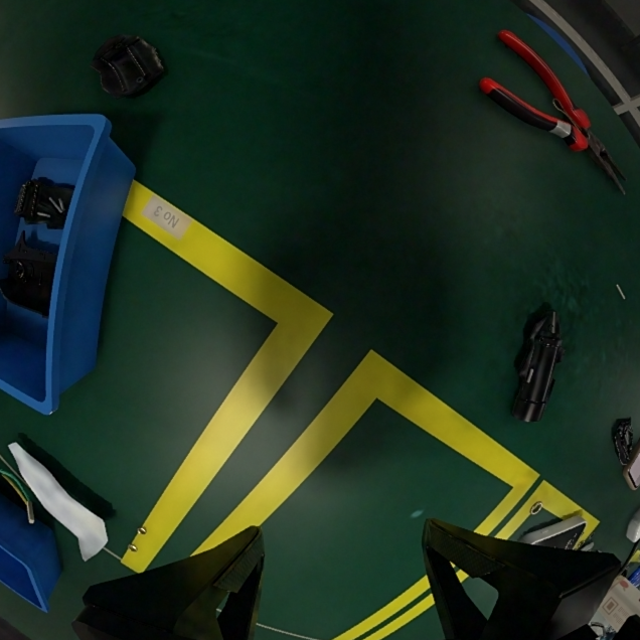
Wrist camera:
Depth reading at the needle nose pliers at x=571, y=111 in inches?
approximately 6.0 inches

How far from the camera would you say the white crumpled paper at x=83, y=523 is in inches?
approximately 5.8 inches

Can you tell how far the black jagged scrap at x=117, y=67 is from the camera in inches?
approximately 5.0 inches

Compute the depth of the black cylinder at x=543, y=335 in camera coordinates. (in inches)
approximately 6.6 inches

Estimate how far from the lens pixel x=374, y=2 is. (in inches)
approximately 5.6 inches

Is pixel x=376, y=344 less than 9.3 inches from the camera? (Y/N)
Y

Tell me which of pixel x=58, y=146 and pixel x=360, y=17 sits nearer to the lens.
pixel x=58, y=146

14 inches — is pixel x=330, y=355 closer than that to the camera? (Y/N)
Y

